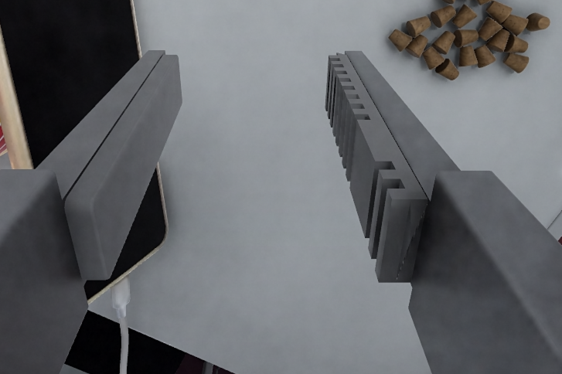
Operator: how much do we translate the arm in the plane at right angles to the fingers to target the white charging cable seen at (120, 295)
[A] right by 7.3 cm, down by 14.8 cm
[B] right by 7.3 cm, up by 14.8 cm
[C] left by 7.3 cm, down by 14.8 cm
[D] left by 7.3 cm, up by 14.8 cm
Robot: C
Operator: how much do we translate the arm in the plane at right angles to the fingers to target pixel (240, 186)
[A] left by 1.1 cm, up by 11.1 cm
[B] left by 1.1 cm, down by 11.1 cm
Robot: B
Operator: My fingers vs pixel (509, 66): how far apart, left to right?
[A] right by 12.7 cm
[B] left by 12.7 cm
Robot: A
Operator: If the gripper moves 4.4 cm in the direction it points, is it still short of the white charging cable seen at (120, 295), or not?
[A] Yes
[B] No
Robot: A
Operator: how far is pixel (479, 32) in front of gripper along the direction its pointing
[A] 6.3 cm
[B] 13.0 cm
[C] 26.8 cm
Robot: B
Operator: Exercise: find the lateral displacement from the fingertips to pixel (479, 32).
[A] left by 11.0 cm
[B] right by 11.0 cm
Robot: B
Operator: I'd like the distance from the camera to pixel (509, 66).
[A] 7.9 cm
[B] 22.8 cm
[C] 13.4 cm
[D] 4.6 cm
Robot: B
